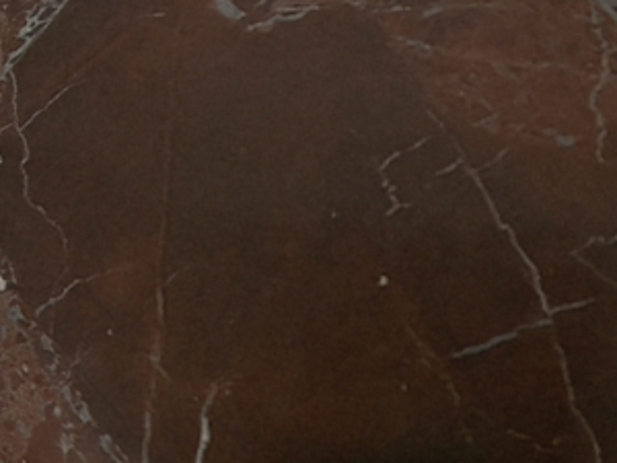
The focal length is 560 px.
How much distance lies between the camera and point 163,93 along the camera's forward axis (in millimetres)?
119

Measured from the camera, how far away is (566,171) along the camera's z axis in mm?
100

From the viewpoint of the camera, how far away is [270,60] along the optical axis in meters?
0.12

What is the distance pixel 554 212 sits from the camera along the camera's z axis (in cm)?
9.9

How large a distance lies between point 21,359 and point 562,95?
0.13m

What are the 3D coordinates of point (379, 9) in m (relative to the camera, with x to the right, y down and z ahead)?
(0.014, -0.047, 0.113)

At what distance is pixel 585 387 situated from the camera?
0.09 meters

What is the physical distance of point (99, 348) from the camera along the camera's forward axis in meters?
0.11

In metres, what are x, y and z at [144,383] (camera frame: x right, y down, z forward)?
(-0.034, 0.030, 0.108)

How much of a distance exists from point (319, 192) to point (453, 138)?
28 mm

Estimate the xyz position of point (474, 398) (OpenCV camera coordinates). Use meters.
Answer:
(0.030, 0.030, 0.096)

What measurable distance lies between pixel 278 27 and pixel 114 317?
0.07 metres

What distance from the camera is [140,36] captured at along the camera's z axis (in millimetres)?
123

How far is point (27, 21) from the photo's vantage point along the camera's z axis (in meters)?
0.13

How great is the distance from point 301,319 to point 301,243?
0.56 inches

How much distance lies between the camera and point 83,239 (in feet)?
0.38
